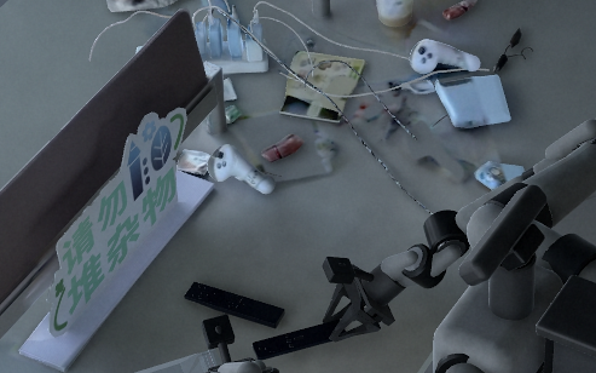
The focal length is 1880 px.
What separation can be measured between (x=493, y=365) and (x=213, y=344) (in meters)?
0.522

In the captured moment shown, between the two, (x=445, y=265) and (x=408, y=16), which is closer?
(x=445, y=265)

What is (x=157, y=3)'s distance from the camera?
377.6cm

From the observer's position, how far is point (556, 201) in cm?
270.8

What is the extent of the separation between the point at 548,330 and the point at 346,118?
113.2cm

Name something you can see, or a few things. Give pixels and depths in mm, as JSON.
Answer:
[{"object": "black remote control", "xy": [291, 344], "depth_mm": 3019}]

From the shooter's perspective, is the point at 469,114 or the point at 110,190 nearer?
the point at 110,190

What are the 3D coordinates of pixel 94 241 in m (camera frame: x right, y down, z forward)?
(-0.333, 0.090, 3.090)

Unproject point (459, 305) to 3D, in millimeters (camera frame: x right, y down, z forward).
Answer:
(216, 159, 2510)

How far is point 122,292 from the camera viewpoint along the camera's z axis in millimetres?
3170

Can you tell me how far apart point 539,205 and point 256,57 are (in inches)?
48.02

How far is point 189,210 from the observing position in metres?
3.316

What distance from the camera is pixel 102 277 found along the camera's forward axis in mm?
3164

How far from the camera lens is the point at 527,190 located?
245.7 cm

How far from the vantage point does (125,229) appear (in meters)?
3.181

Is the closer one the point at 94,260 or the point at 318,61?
the point at 94,260

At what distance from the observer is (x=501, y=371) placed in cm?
245.1

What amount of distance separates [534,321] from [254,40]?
119.7 cm
